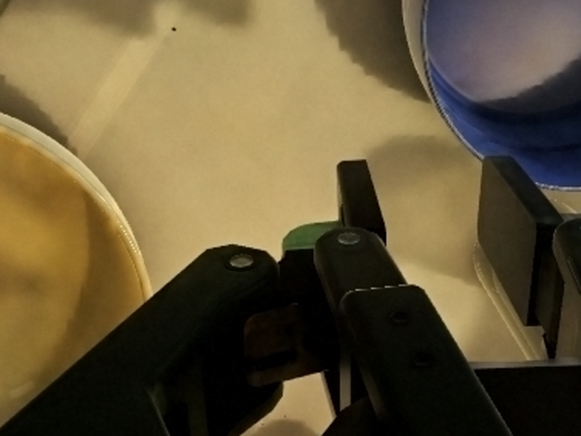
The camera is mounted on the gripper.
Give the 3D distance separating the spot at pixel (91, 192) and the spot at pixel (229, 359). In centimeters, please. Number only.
10.7
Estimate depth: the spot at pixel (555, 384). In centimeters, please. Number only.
9.5
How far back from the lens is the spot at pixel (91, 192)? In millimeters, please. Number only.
213
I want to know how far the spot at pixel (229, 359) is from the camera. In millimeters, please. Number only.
122
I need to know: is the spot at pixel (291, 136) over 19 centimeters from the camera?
yes
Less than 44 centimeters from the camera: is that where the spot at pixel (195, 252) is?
yes
